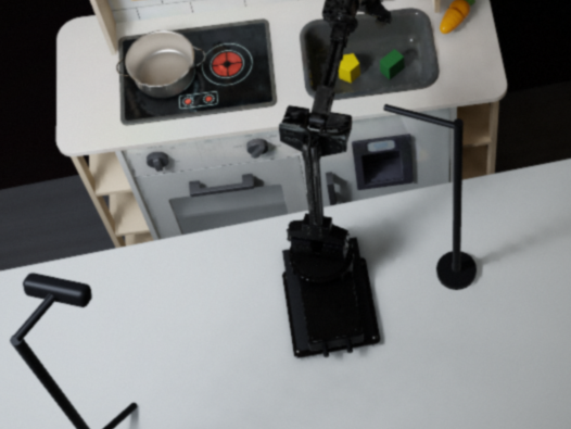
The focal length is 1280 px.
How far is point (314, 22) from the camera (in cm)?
238.5
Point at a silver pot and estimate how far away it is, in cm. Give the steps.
Position in the image: (167, 71)
Endpoints: (134, 41), (189, 84)
Apparent size = √((189 − 134)² + (84 − 41)²) = 70 px
Physical size ≈ 12.5 cm
Distance = focal length × physical size / apparent size = 1280 × 12.5 / 70 = 228.6 cm
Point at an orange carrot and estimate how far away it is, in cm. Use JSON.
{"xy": [459, 11], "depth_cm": 236.0}
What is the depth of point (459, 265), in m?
2.217
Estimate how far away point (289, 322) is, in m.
2.193
